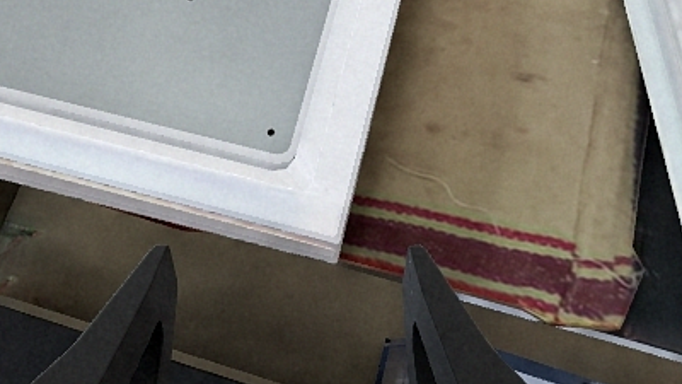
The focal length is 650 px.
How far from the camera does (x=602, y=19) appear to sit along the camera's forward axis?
10.97 inches

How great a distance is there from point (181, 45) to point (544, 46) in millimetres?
152

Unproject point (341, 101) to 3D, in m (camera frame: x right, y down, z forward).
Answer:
(0.000, -0.028, 0.197)

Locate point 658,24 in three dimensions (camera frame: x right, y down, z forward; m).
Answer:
(0.121, -0.064, 0.250)

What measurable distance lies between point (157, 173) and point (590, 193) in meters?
0.167

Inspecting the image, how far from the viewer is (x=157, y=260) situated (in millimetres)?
124

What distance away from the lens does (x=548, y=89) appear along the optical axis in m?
0.270

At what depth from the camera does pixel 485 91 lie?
0.885 feet

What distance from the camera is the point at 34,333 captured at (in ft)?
2.361

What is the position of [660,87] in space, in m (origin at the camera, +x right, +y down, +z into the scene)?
(0.119, -0.039, 0.246)

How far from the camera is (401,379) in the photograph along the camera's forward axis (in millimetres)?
766

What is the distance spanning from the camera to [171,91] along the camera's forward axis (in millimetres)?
218

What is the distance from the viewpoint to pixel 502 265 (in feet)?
0.826

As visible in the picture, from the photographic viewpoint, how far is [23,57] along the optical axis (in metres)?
0.218
